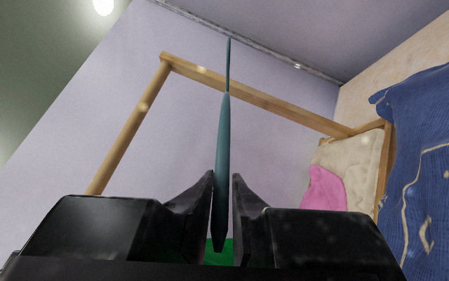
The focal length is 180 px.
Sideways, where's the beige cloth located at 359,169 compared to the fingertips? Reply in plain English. The horizontal offset in the image from the tool tip to the beige cloth located at 359,169 is 277 millimetres right.
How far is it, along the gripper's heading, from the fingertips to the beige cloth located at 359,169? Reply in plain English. Only counting the approach direction, the beige cloth located at 359,169 is forward of the fingertip plane by 150 millimetres.
